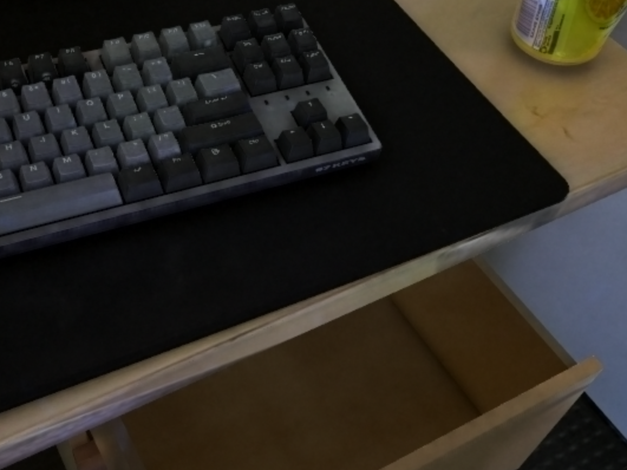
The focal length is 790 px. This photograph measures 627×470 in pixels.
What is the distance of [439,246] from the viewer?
0.47m

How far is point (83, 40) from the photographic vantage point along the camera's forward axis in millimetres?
549

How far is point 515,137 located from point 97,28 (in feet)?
0.98

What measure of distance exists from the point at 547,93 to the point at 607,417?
2.870 feet

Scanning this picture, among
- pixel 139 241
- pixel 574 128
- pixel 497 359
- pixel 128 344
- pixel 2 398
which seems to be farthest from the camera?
pixel 497 359

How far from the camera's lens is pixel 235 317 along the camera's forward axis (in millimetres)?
419

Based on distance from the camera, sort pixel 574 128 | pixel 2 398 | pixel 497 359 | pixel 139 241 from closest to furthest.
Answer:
pixel 2 398
pixel 139 241
pixel 574 128
pixel 497 359

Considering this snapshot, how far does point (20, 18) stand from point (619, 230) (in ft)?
2.84

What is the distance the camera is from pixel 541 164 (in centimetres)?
52.3

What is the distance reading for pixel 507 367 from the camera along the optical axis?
2.485ft

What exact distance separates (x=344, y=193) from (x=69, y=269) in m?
0.17

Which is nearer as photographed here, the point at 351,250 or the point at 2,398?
the point at 2,398

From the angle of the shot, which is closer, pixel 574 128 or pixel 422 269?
pixel 422 269

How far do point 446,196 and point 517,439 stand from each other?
306mm

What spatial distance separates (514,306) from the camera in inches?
28.20

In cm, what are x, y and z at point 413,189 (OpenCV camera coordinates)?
(6.1, -2.8, 49.5)

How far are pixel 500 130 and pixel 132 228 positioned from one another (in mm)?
253

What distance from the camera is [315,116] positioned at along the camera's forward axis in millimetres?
485

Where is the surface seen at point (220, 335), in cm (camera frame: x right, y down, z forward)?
(-5.0, 5.4, 41.5)

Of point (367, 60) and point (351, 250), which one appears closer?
point (351, 250)

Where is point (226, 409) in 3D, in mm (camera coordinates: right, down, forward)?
(-89, 177, 787)

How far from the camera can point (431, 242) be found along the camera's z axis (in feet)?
1.54

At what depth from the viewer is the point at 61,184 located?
0.43m
